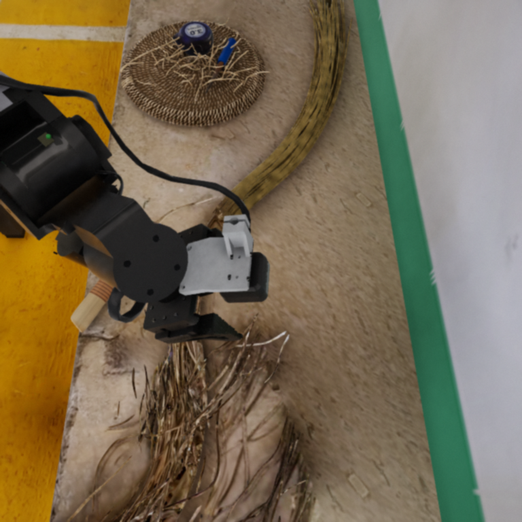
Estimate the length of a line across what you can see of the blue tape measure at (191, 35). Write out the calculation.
True size ≈ 5.9 cm
Edge pixels: (181, 26), (209, 50)
Apparent size = √((209 − 181)² + (50 − 26)²) = 37 px
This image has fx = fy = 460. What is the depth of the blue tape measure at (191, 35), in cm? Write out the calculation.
Depth = focal length × true size ÷ apparent size = 460 × 5.9 ÷ 37 = 73.4 cm
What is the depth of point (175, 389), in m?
0.533
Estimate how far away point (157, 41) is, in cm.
79.1
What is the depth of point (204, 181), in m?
0.465
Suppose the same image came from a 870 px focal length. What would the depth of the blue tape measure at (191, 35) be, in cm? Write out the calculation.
Depth = focal length × true size ÷ apparent size = 870 × 5.9 ÷ 37 = 138.7 cm
